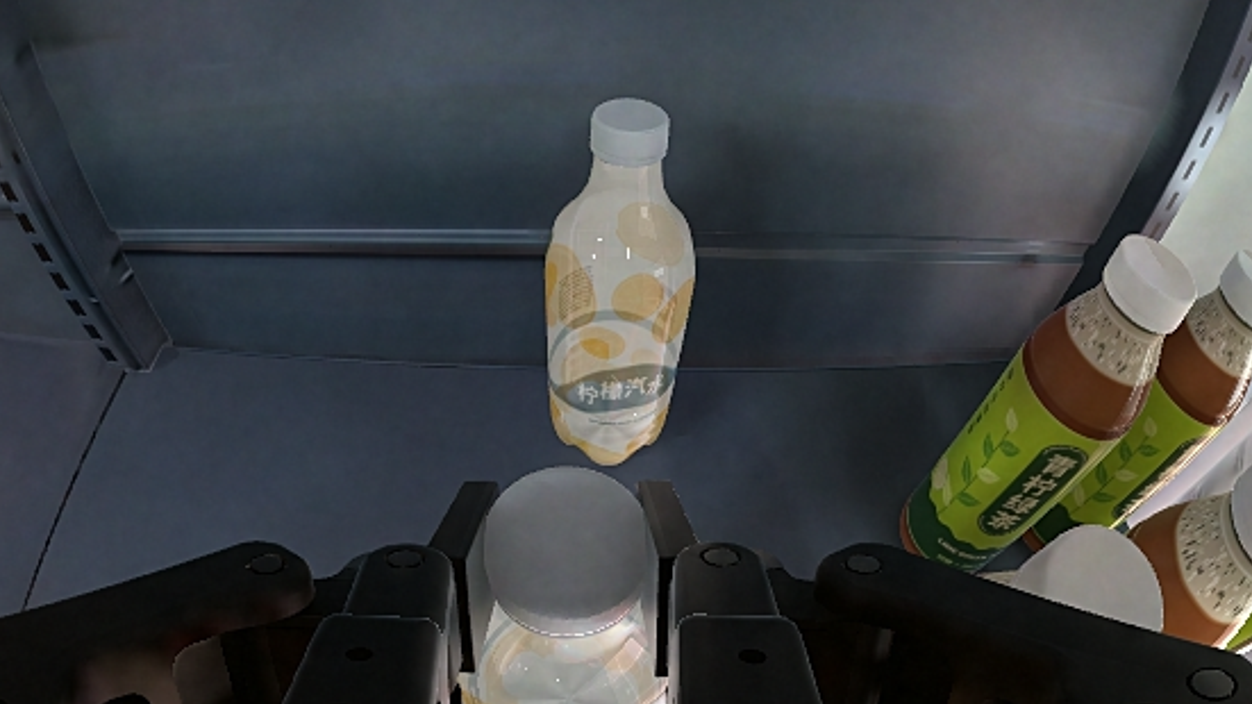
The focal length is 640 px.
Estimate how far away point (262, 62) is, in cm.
27.4
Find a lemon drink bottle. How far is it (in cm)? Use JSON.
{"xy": [632, 344], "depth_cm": 27.4}
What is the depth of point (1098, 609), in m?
0.09
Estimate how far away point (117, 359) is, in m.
0.38
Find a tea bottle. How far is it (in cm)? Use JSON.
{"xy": [973, 516], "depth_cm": 25.0}
